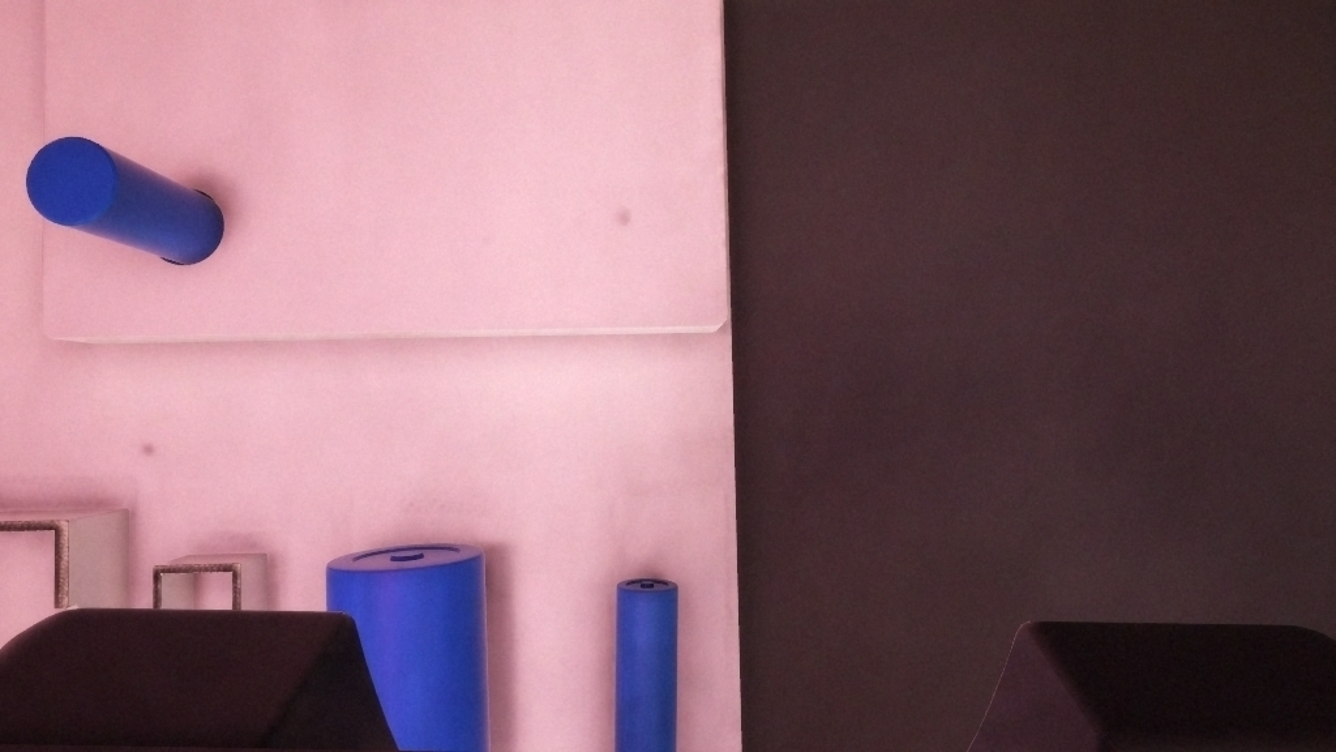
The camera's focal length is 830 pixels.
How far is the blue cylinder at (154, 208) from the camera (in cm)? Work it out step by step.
Actual size ~ 3.9 cm
Endpoints: (28, 166), (223, 231)
Size in the image = sqrt((223 - 28)**2 + (231 - 166)**2) = 206 px
Distance from the camera = focal length * actual size / size in the image = 830 * 3.9 / 206 = 15.7 cm
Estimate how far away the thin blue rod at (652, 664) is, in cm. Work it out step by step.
Actual size ~ 1.4 cm
Endpoints: (614, 664), (677, 665)
Size in the image = sqrt((677 - 614)**2 + (665 - 664)**2) = 63 px
Distance from the camera = focal length * actual size / size in the image = 830 * 1.4 / 63 = 18.4 cm
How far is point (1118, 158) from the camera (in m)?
0.209
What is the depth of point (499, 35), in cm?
18.6
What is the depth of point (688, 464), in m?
0.197
